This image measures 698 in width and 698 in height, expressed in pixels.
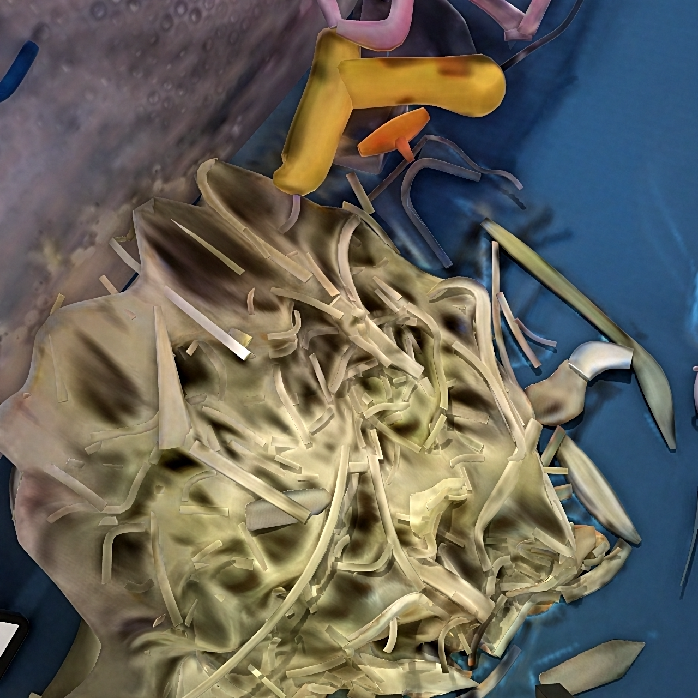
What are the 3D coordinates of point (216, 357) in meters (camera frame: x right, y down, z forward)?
(-0.065, 0.004, 0.300)

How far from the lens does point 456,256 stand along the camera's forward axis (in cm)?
36.4

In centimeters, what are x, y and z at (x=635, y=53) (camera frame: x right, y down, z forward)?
(18.4, -19.0, 39.6)

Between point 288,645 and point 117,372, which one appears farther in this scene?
point 117,372

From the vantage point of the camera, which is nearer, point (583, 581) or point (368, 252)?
point (583, 581)

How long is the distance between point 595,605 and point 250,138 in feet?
1.124

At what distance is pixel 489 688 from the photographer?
0.943ft

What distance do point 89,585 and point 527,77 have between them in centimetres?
38.7

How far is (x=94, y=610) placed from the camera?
0.907ft

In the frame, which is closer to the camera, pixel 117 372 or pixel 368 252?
pixel 117 372

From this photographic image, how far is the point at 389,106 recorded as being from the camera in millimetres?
366

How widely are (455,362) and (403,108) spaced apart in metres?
0.171

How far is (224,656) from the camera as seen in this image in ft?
0.948

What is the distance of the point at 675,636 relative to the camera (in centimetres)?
28.7

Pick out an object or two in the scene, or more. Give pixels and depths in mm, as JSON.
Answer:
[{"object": "husk offcut", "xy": [580, 667], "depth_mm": 285}, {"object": "yellow bent toy", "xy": [344, 70], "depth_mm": 349}, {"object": "green husk leaf", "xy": [661, 399], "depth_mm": 317}, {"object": "husk shred", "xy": [582, 362], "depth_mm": 326}, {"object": "pink armed safety glasses", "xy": [361, 30], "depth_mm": 346}]

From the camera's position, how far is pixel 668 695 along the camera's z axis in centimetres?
28.0

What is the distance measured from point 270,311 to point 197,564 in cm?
12.0

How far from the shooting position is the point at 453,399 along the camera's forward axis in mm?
323
